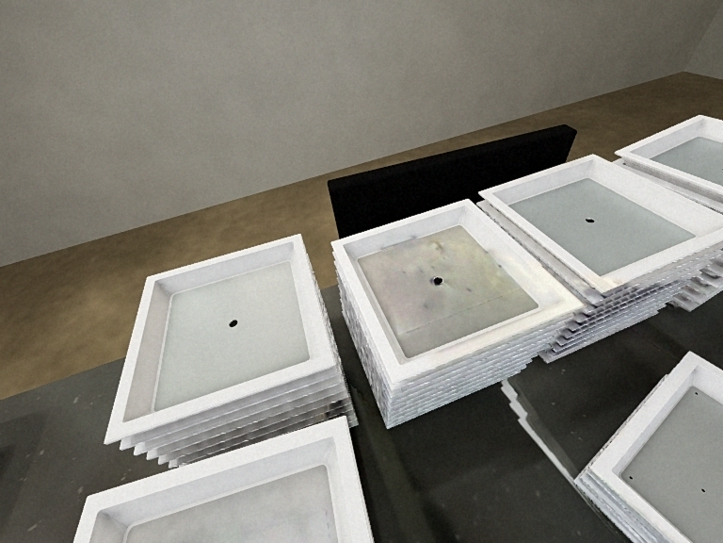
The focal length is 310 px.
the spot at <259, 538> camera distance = 0.22 m
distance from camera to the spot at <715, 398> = 0.34 m
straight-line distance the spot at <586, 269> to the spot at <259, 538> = 0.37 m
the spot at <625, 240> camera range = 0.37 m
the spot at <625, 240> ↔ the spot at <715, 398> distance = 0.20 m
